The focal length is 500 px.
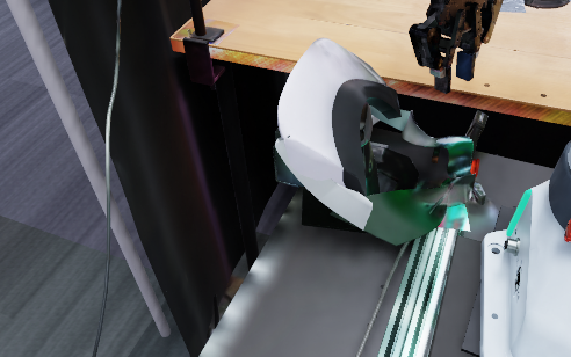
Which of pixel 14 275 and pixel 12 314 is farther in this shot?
pixel 14 275

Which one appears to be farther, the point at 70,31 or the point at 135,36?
the point at 135,36

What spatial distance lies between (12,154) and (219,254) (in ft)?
3.806

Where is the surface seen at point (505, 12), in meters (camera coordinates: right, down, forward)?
(0.407, -0.309, 0.932)

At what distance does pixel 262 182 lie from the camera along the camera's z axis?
5.515 feet

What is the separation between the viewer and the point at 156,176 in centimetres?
100.6

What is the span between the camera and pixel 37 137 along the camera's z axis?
212.3cm

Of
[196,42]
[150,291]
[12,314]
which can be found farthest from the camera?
[12,314]

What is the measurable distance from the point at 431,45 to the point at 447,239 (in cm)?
22.1

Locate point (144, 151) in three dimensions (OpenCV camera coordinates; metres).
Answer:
(-0.263, -0.051, 0.938)

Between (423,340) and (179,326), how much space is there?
81.5 centimetres

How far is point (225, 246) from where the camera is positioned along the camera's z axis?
146.9cm

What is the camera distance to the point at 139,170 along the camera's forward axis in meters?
0.917

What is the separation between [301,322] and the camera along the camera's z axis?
52.6 cm

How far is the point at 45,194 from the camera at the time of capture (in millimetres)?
1879

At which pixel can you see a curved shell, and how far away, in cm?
(346, 84), 52.8 cm

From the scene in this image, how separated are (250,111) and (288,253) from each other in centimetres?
90.0

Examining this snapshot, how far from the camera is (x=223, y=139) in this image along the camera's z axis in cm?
130.0
